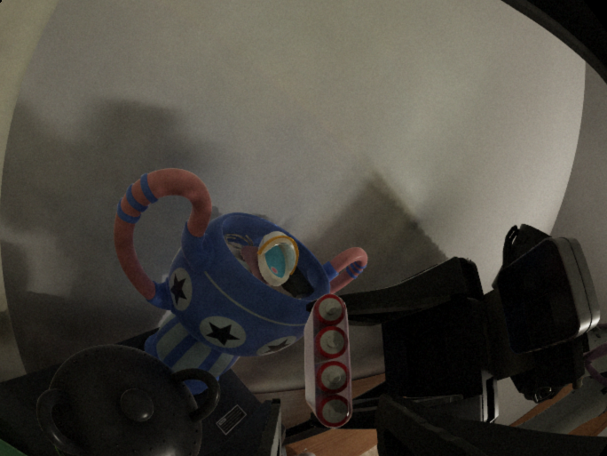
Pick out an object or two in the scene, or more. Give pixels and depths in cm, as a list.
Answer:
- black pot lid [126,422]: 9.8 cm

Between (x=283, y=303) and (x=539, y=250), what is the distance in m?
0.171

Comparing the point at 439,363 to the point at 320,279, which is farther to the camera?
the point at 320,279

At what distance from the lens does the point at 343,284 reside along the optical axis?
352 millimetres

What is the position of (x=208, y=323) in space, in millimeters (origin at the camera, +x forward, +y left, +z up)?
(183, 74, -74)

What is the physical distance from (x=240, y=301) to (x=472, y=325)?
0.152 meters

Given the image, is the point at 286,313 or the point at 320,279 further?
the point at 320,279

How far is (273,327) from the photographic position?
0.197 m

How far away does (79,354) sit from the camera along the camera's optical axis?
4.64 inches

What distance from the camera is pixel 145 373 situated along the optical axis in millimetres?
138

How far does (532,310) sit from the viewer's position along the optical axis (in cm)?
8.2

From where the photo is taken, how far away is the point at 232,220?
0.863 feet

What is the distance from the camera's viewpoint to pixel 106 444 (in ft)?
0.261

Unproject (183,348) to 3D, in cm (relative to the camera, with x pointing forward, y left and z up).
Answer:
(23.8, 13.0, -13.0)

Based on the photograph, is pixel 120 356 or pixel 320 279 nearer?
pixel 120 356

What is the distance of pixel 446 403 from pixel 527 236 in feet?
0.465

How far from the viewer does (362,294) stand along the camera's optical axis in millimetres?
104

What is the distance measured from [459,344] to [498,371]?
0.113ft
